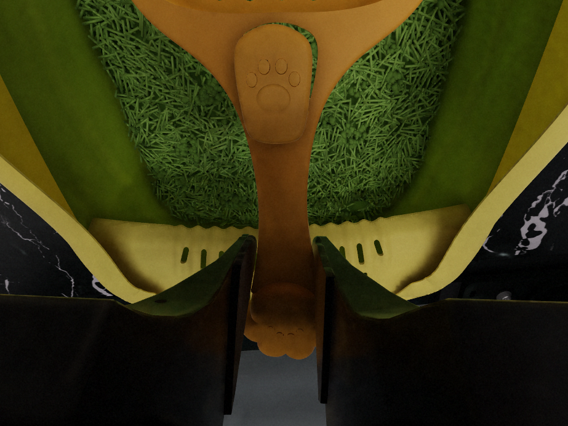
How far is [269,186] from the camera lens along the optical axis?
11.1cm

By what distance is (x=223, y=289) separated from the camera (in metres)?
0.09

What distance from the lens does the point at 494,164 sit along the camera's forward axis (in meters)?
0.19

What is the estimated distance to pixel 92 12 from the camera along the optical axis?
19.8 centimetres

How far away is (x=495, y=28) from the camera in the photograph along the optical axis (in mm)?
174

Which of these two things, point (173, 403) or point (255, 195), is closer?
point (173, 403)

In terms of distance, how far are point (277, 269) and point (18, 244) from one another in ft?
1.05

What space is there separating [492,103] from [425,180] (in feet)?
0.25

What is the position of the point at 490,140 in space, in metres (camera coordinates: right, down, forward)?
(0.124, -0.044, 0.189)

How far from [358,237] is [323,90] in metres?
0.13

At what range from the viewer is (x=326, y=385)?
10.7cm

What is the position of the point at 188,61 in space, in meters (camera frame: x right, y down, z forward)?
(-0.062, -0.098, 0.209)

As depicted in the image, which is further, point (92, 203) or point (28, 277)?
point (28, 277)

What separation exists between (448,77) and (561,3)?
77 mm

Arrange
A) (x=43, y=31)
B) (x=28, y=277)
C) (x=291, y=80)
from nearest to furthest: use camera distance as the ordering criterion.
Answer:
(x=291, y=80) < (x=43, y=31) < (x=28, y=277)

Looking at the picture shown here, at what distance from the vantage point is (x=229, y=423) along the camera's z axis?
53.8 centimetres

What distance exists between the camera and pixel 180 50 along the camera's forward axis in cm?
20.4
